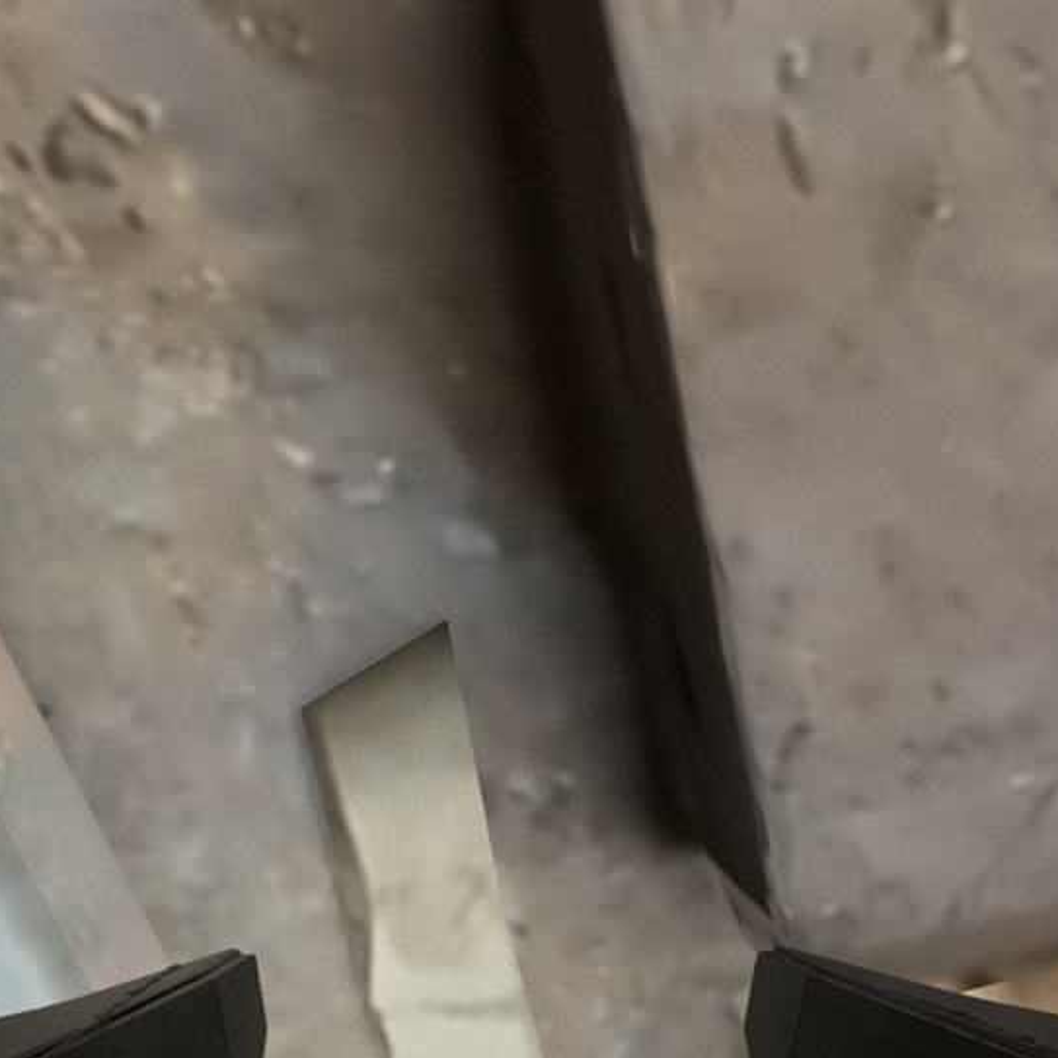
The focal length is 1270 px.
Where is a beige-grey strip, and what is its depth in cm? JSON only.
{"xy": [445, 988], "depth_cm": 24.3}
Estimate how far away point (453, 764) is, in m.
0.236
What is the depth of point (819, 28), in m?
0.174
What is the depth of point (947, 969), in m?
0.198
